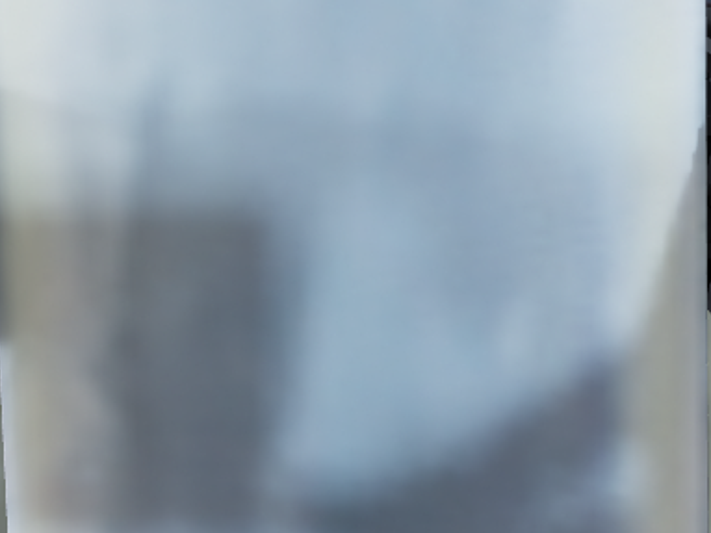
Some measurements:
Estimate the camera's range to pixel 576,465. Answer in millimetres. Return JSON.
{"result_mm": 84}

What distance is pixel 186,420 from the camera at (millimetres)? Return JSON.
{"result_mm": 83}

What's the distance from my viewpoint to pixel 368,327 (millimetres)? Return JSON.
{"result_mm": 83}

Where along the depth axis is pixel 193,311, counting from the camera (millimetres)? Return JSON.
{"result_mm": 83}

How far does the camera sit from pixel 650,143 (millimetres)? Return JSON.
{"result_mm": 83}

